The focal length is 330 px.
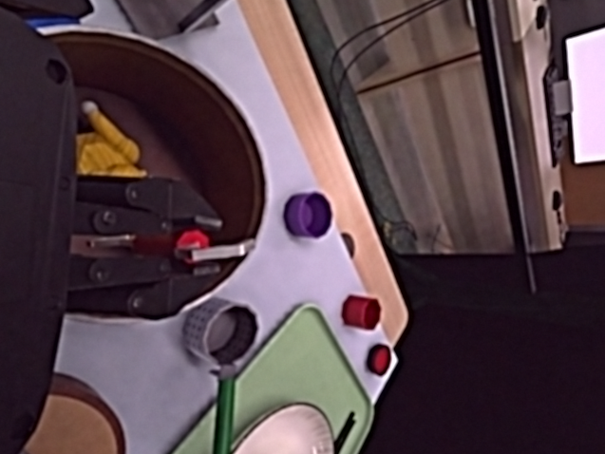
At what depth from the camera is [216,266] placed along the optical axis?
0.170m

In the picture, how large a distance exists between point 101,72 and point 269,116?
0.605 feet

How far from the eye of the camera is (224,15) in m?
0.359

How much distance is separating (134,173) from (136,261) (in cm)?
16.7

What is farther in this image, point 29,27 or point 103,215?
point 103,215

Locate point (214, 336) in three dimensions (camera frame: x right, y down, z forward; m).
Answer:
(-0.084, 0.111, 0.348)

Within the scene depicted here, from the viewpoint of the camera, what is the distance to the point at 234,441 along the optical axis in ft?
1.183

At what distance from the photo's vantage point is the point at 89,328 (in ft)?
0.931

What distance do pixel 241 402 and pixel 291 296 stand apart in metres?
0.125

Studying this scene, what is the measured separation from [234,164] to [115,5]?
0.165 m

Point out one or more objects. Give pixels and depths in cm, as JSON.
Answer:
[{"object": "strainer basket", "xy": [205, 331], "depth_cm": 30.0}, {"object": "purple container", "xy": [315, 221], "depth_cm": 43.4}, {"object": "utensil", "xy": [177, 245], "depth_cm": 15.0}, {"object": "chopping block", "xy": [96, 444], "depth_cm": 25.4}]

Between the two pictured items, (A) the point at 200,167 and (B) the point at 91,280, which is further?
(A) the point at 200,167

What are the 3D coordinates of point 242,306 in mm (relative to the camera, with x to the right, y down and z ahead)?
(-53, 76, 324)

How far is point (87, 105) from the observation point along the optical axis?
24.6cm

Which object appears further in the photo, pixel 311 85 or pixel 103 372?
pixel 311 85

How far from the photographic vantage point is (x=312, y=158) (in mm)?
474

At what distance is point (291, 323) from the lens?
414 millimetres

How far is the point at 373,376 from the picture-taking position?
1.768ft
